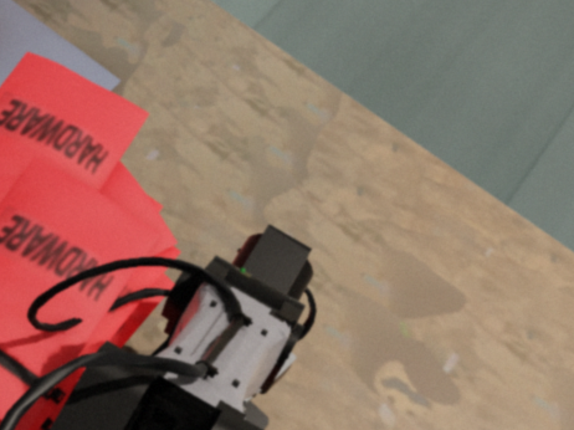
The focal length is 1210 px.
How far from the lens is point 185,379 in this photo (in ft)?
1.911

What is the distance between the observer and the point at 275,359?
0.731 metres

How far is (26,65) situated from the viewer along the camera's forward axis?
1009mm

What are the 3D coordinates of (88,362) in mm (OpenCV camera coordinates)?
(-83, 62, 501)

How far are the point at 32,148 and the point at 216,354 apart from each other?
0.399 m

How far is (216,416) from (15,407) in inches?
4.87

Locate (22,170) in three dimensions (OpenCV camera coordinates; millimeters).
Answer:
(-209, -35, 946)

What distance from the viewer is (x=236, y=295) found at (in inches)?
28.92

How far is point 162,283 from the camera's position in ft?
3.258

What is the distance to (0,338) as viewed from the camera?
33.91 inches

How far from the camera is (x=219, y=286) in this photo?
0.721m

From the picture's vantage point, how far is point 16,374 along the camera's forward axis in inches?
33.58

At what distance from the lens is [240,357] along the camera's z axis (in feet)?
2.133

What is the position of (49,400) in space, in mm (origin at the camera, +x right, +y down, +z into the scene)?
(-178, 139, 892)
